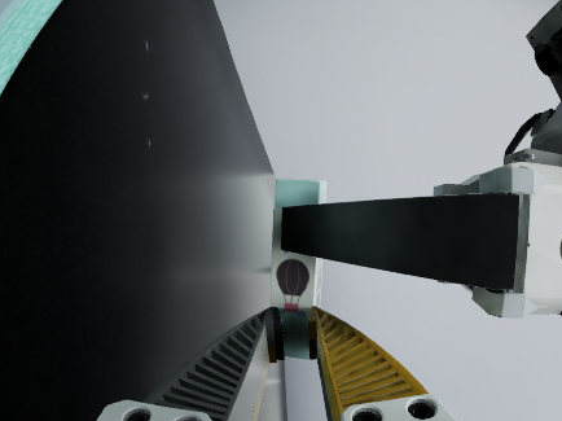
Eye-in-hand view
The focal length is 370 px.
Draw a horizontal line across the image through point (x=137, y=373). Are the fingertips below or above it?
above
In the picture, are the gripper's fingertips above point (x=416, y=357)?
yes
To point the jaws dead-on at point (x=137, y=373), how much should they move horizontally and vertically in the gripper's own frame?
0.096 meters left, 0.058 meters down
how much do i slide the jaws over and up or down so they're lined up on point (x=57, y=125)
0.109 meters left, 0.065 meters up
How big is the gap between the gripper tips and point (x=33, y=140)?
0.125 meters
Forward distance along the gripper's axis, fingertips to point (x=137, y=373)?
0.026 meters
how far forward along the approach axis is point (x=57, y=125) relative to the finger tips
0.025 meters
